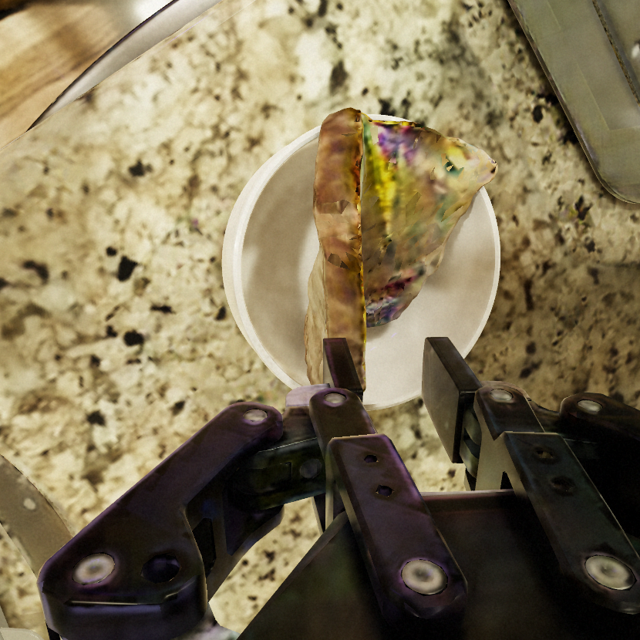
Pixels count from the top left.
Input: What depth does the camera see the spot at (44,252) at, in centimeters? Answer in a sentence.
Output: The depth is 21.9 cm.
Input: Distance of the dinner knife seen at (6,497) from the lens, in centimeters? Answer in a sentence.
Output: The dinner knife seen at (6,497) sits about 22.7 cm away.
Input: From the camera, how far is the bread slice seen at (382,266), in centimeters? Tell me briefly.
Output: Maybe 22.1 cm.
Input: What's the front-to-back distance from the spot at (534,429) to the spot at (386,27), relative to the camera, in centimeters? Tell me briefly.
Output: 13.5 cm, approximately.
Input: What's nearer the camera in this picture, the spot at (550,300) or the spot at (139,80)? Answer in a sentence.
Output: The spot at (139,80) is nearer.
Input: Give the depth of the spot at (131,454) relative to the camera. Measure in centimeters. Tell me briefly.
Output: Around 24.3 cm.
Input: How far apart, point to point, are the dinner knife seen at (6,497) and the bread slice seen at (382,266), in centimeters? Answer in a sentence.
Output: My estimate is 17.9 cm.
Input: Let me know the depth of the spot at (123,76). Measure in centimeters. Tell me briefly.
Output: Around 21.9 cm.
